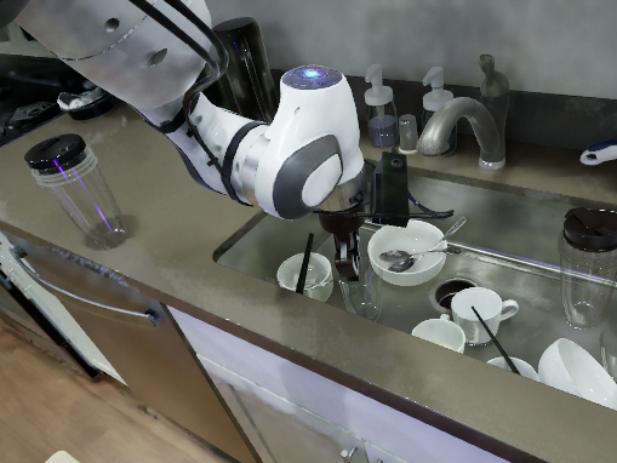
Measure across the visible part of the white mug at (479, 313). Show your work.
Physical size ≈ 9.5 cm
Edge pixels: (456, 294), (498, 329)
Size in pixels = sqrt((498 - 456)^2 + (329 - 294)^2) = 55 px
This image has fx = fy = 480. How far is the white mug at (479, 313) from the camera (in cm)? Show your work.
Distance from the camera = focal length * physical size / size in pixels = 480 * 9.5 / 55 = 82.9 cm
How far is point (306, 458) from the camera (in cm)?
109.5
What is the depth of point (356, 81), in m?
1.101
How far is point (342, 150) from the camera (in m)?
0.583
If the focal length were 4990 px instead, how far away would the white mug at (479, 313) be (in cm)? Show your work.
Distance from the camera = focal length * physical size / size in pixels = 4990 * 9.5 / 55 = 861.9 cm
